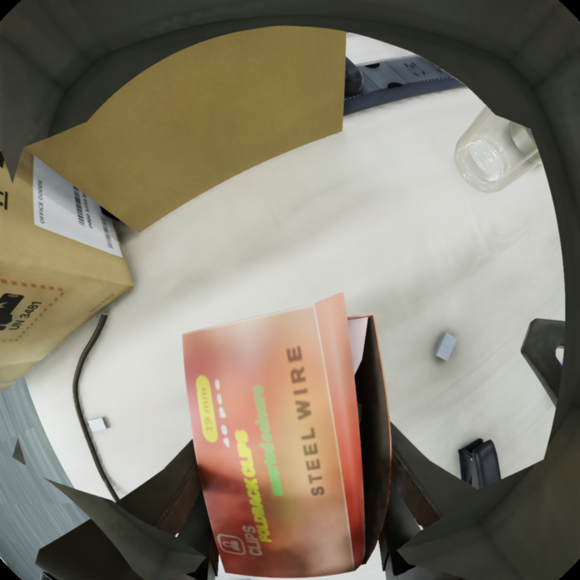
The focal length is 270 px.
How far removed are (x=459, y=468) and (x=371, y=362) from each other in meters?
0.230

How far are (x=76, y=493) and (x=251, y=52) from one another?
0.636 feet

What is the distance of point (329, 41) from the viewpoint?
12.9cm

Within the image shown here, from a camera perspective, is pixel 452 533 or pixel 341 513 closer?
pixel 452 533

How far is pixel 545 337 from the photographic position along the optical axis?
2.79 inches

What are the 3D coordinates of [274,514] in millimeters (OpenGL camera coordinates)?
(-4, -60, -56)

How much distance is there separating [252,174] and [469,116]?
10.54 inches

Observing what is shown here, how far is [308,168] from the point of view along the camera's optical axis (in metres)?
0.226

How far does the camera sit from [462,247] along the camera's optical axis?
21.2cm

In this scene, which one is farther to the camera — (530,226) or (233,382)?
(530,226)

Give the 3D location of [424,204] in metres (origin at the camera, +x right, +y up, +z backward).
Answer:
(0.122, 0.077, -0.218)

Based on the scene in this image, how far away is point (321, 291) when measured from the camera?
0.214 metres

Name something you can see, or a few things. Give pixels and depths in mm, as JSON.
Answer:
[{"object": "dark cord", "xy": [97, 330], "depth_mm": 212}, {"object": "blue-grey staple strip", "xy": [446, 343], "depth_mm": 198}, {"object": "red cardboard box", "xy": [254, 456], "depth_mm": 58}]

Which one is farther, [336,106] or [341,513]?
[336,106]

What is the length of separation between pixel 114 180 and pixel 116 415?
21.2 cm

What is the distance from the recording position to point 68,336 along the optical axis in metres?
0.215

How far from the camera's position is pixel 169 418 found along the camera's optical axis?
20.7cm

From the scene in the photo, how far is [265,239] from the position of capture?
0.220m
